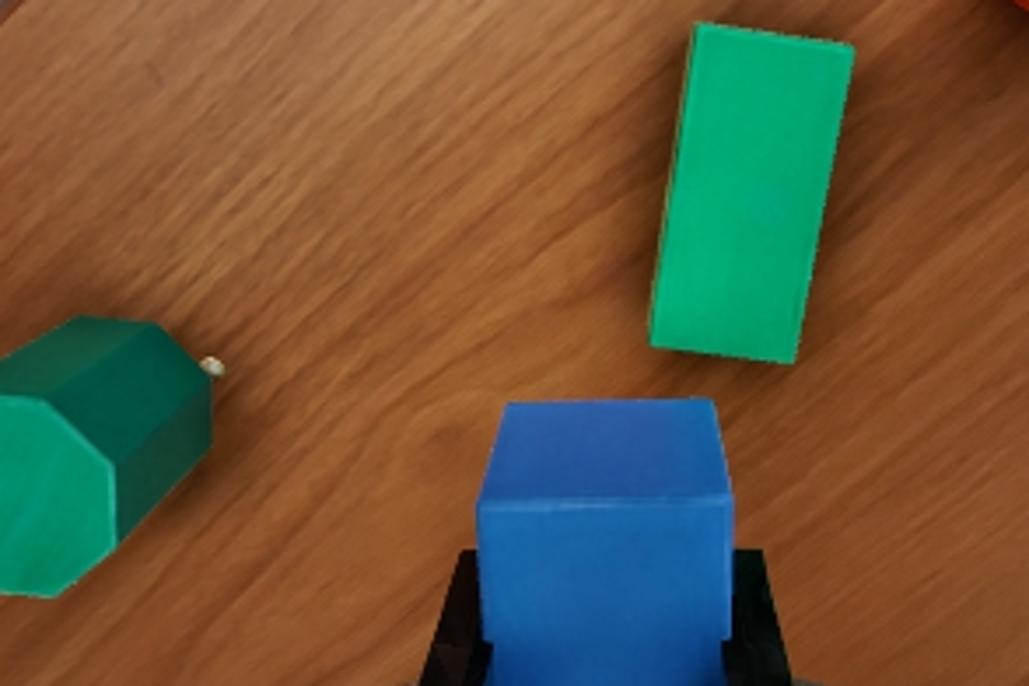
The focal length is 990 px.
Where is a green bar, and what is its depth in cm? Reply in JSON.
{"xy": [761, 253], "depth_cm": 18.4}
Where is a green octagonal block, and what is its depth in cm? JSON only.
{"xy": [47, 425], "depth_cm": 16.3}
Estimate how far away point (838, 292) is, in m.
0.202
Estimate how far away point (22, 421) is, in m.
0.163
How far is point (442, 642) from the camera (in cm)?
11.6
